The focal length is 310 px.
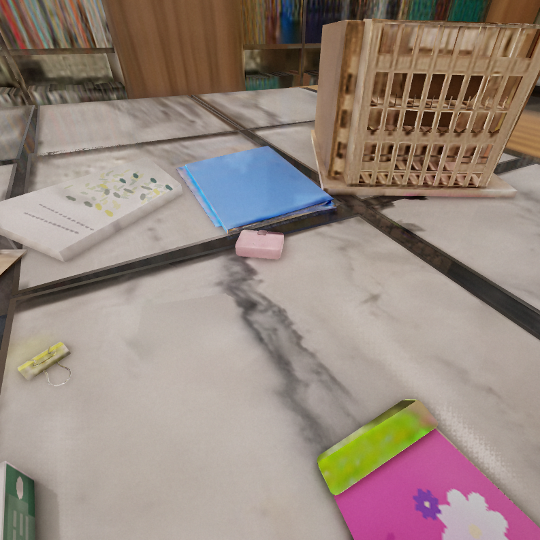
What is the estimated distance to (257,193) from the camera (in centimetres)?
61.0

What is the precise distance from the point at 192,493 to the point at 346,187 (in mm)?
550

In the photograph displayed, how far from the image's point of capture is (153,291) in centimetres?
40.8

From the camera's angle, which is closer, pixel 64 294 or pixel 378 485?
pixel 378 485

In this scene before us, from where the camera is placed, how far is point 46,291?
1.356 ft

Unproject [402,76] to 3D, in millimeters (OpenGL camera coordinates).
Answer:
(239, 344, -551)

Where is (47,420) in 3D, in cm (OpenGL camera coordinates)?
(-19.6, -13.4, -27.7)

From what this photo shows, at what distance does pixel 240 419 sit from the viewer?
27.1 cm

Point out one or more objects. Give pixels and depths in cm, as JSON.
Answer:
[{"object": "blue folder", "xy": [226, 182], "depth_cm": 65.2}, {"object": "yellow binder clip", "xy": [30, 370], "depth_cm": 30.9}, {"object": "pink block", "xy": [259, 243], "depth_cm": 45.6}, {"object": "white book", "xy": [30, 217], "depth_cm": 52.6}]

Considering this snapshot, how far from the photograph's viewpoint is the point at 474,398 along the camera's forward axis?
0.913 ft

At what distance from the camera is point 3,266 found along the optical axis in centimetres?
45.0

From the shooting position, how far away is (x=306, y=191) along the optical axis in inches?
23.98

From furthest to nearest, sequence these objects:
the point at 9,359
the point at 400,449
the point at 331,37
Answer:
the point at 331,37 > the point at 9,359 > the point at 400,449

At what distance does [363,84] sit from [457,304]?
387mm

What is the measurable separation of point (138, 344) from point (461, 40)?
2.105 ft

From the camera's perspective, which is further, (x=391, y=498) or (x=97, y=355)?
(x=97, y=355)

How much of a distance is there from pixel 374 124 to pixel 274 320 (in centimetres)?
45.8

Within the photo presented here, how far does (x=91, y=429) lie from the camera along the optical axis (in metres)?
0.270
